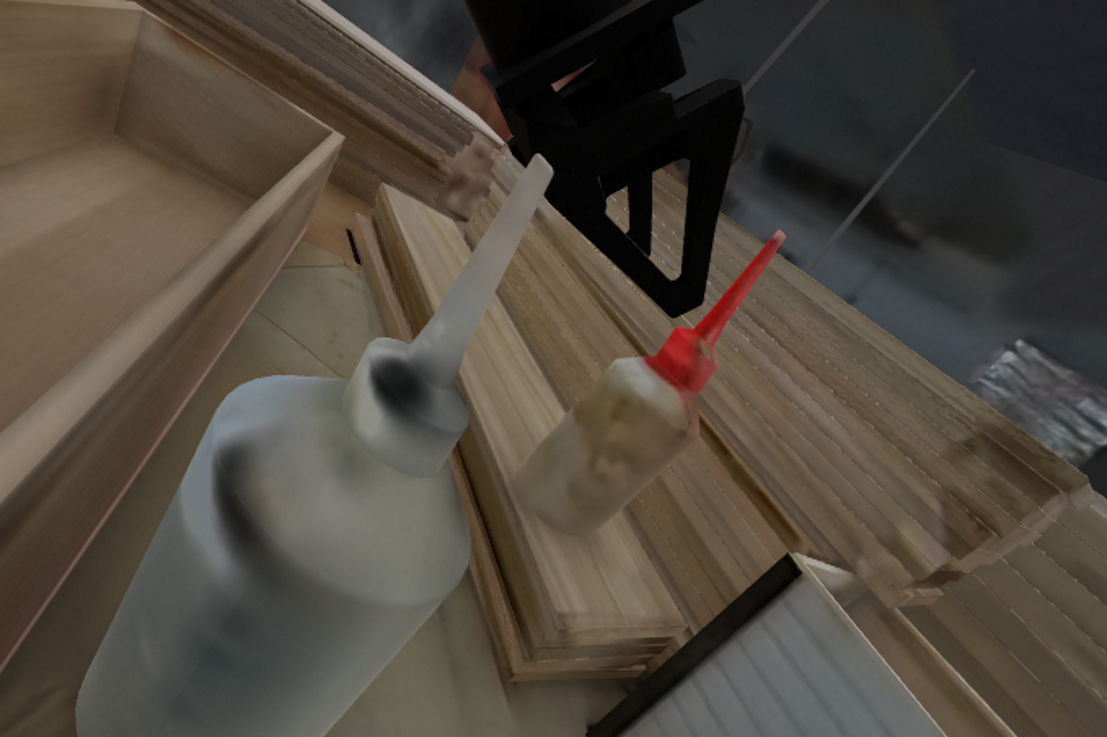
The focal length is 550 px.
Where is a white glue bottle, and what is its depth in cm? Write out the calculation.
Location: (251, 625)
Edge pixels: (149, 543), (387, 662)
Span in the image = √((387 − 149)² + (662 − 543)²) = 266 px
True span ≈ 6.7 cm
Depth = focal length × true span / span in the image = 550 × 6.7 / 266 = 13.9 cm
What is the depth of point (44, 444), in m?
0.122
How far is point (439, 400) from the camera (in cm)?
13.3
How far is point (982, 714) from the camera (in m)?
0.256
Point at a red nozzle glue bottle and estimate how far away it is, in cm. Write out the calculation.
Location: (625, 444)
Edge pixels: (542, 521), (674, 378)
Span in the image = √((674 − 542)² + (521 − 378)²) = 195 px
True span ≈ 10.1 cm
Depth = focal length × true span / span in the image = 550 × 10.1 / 195 = 28.5 cm
